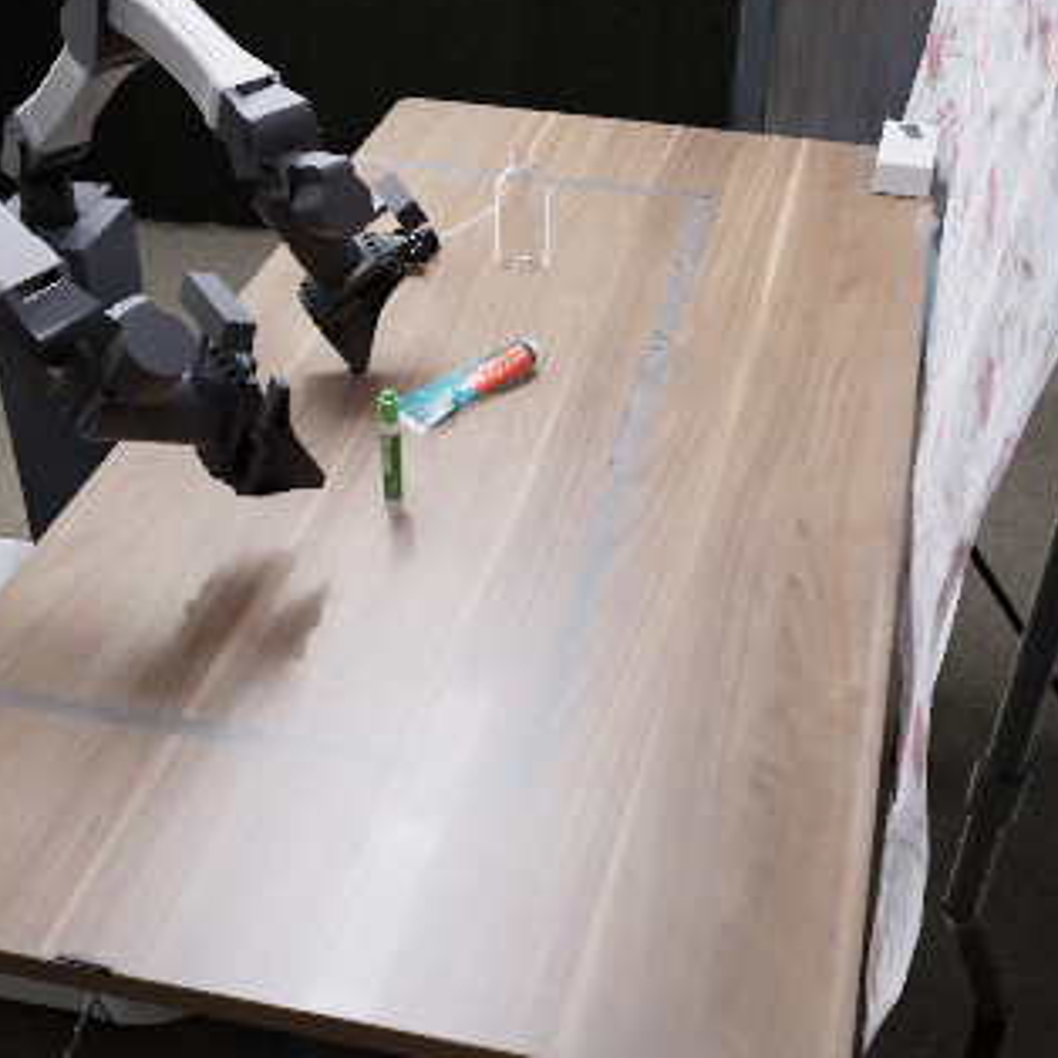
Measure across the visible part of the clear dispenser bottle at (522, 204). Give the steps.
True size ≈ 14.0 cm
Edges: (522, 145), (522, 275)
Apparent size = 275 - 145 = 130 px
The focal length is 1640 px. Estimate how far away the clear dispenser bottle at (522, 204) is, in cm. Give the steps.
Depth = focal length × true size / apparent size = 1640 × 14.0 / 130 = 176.6 cm
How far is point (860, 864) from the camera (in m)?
1.129
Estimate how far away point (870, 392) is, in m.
1.638
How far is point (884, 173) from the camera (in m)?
2.000
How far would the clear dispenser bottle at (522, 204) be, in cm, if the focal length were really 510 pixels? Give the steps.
Depth = focal length × true size / apparent size = 510 × 14.0 / 130 = 54.9 cm
